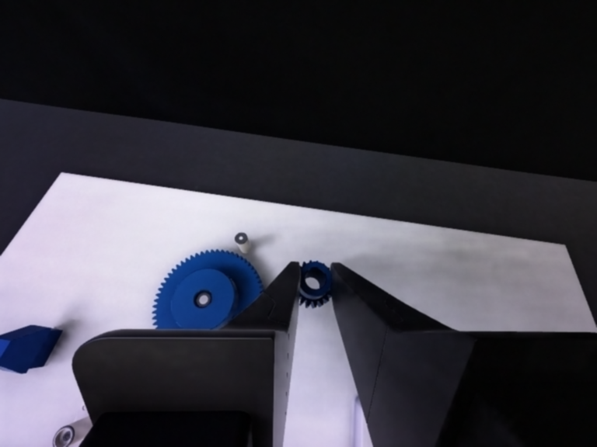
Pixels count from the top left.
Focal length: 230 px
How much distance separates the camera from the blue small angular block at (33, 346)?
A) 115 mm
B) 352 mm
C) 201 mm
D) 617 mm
A)
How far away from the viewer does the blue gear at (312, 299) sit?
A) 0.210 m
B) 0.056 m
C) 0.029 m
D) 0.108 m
D)
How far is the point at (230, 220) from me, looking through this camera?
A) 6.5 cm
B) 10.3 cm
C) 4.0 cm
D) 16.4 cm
D)
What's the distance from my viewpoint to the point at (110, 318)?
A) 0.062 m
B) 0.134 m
B)
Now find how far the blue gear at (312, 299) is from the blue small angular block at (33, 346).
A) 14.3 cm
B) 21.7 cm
A)
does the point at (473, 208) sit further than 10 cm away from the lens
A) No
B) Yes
B)
